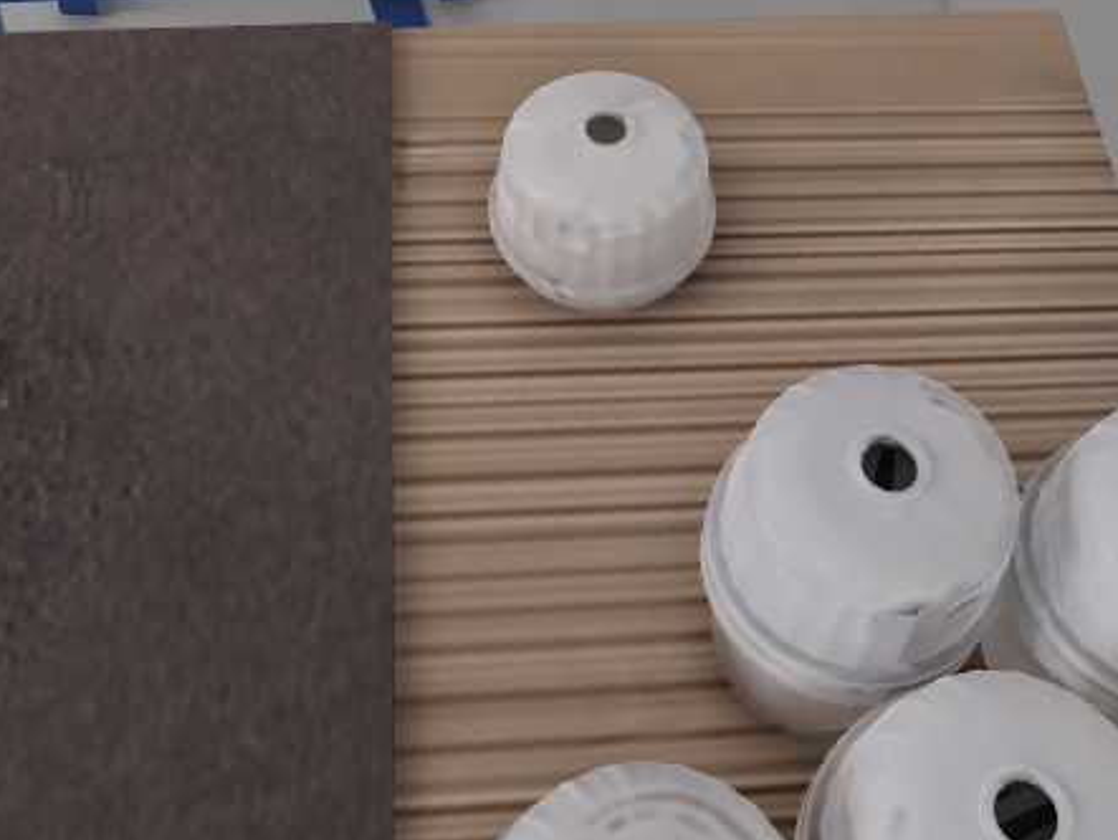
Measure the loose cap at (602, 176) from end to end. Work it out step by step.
Real span ≈ 5.1 cm
Endpoints: (602, 70), (602, 311)
Span in pixels = 311 - 70 = 241 px
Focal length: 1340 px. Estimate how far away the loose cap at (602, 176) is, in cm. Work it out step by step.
Depth = focal length * real span / span in pixels = 1340 * 5.1 / 241 = 28.4 cm
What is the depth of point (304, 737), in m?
0.231
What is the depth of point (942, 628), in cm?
19.5
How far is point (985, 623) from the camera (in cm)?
20.8
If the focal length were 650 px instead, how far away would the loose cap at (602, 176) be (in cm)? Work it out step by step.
Depth = focal length * real span / span in pixels = 650 * 5.1 / 241 = 13.8 cm
